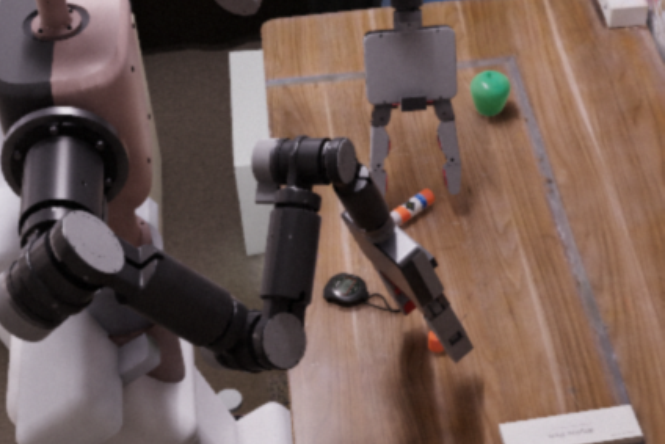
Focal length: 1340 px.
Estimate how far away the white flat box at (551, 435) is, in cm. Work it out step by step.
True span ≈ 19.3 cm
Edge pixels: (502, 443), (638, 423)
Span in the image = √((638 - 502)² + (443 - 423)²) = 137 px
Distance from the camera = focal length · true span / span in the image = 1340 · 19.3 / 137 = 188.8 cm
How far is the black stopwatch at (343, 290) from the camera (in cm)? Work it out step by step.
True span ≈ 6.9 cm
Edge pixels: (323, 290), (366, 290)
Span in the image = 366 - 323 = 43 px
Distance from the camera = focal length · true span / span in the image = 1340 · 6.9 / 43 = 215.0 cm
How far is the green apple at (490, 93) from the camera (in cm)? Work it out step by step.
True span ≈ 7.9 cm
Edge pixels: (490, 70), (490, 116)
Span in the image = 116 - 70 = 46 px
Distance from the camera = focal length · true span / span in the image = 1340 · 7.9 / 46 = 230.1 cm
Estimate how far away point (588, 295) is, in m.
2.080
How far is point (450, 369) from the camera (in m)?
2.004
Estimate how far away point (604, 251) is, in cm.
214.3
